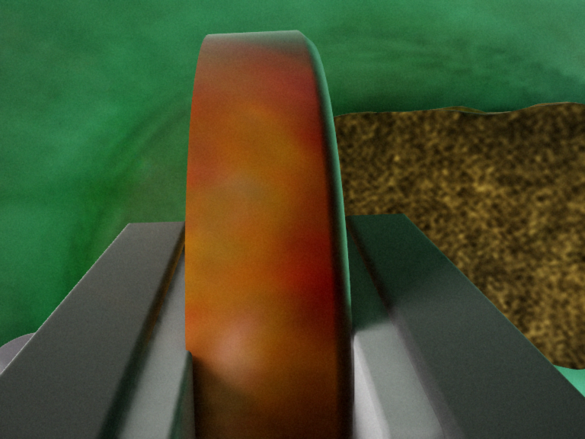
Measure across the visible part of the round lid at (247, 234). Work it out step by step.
True size ≈ 1.1 cm
Edge pixels: (185, 235), (346, 234)
Size in the image = √((346 − 185)² + (235 − 234)²) = 161 px
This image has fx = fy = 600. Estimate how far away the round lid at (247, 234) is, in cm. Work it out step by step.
Distance = focal length × true size / size in the image = 600 × 1.1 / 161 = 4.1 cm
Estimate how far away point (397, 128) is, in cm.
17.2
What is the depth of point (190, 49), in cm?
20.1
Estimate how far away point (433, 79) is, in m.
0.19
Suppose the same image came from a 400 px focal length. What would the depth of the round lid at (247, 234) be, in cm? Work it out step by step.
Distance = focal length × true size / size in the image = 400 × 1.1 / 161 = 2.7 cm
